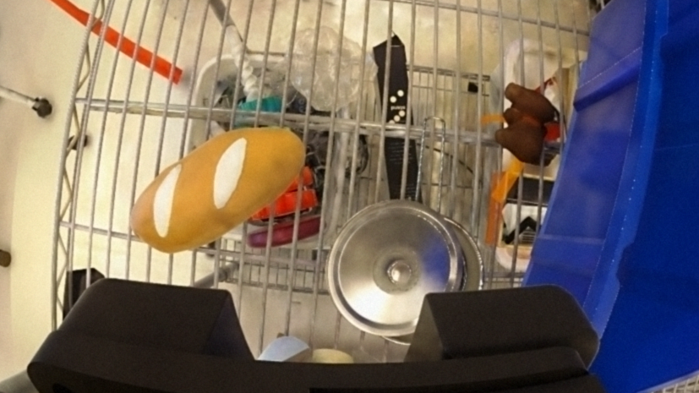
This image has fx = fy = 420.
Input: The brown plush toy at x=518, y=118, relative to the gripper: left side or right side? Use a full sentence.
Output: From the hand's current position, the brown plush toy at x=518, y=118 is to the right.
Input: The blue plastic bin at x=643, y=87, relative to the gripper: left side or right side? Use a full sentence.
Output: From the hand's current position, the blue plastic bin at x=643, y=87 is to the right.
Input: The silver lid at x=396, y=237, relative to the gripper: left side or right side? Use a full sentence.
Output: From the hand's current position, the silver lid at x=396, y=237 is to the right.
Input: The bread loaf toy at x=184, y=210, relative to the gripper: left side or right side? Use a full sentence.
Output: From the hand's current position, the bread loaf toy at x=184, y=210 is to the left.
Input: Would a 30 centimeters advance of the TCP along its approach vector fall short of the silver lid at x=396, y=237? Answer yes or no.
Output: no
Input: How far is the bread loaf toy at x=184, y=210 from me, looking through this camera? Use a full sentence.
Output: From the lens, the bread loaf toy at x=184, y=210 is about 26.2 centimeters away.
Input: How far forward of the tool tip is the brown plush toy at x=518, y=118, along the tool axis? Use a full sentence.
Output: Only counting the approach direction, the brown plush toy at x=518, y=118 is forward of the fingertip plane by 19.0 centimeters.
Input: How far forward of the tool tip is the blue plastic bin at x=643, y=87, along the tool axis? Use a full sentence.
Output: The approach-axis offset between the TCP and the blue plastic bin at x=643, y=87 is 9.6 centimeters.
